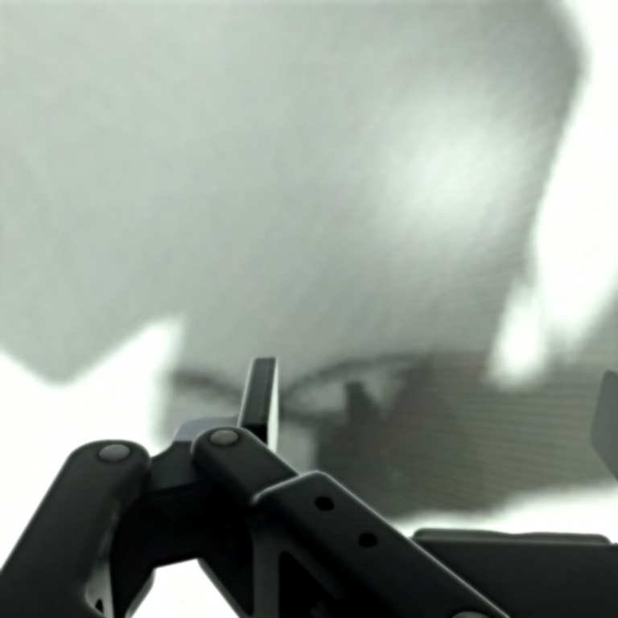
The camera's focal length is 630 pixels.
Question: Estimate how far from the lens the spot at pixel 155,198 is. I need it in cm. No need to be exact. Spell it out.
Answer: Twenty-three centimetres

Question: whats closer to the camera the spot at pixel 294,566 or the spot at pixel 484,79
Answer: The spot at pixel 294,566

Question: Which sits closer to the camera, the spot at pixel 22,505 or the spot at pixel 53,182, in this frame?
Answer: The spot at pixel 53,182

Question: At what distance from the camera does the spot at pixel 400,184 appear (cm)? No need to be exact. Spell it out.
Answer: Twenty-three centimetres

Question: How far is the spot at pixel 172,330 from where the picture was taken (cm)? No need to be exact. Spell it out.
Answer: Twenty-five centimetres

Question: Checking: how far is the spot at pixel 22,505 from the spot at pixel 400,184 (cm)? No need to be exact. Spell it out.
Answer: Twenty-one centimetres

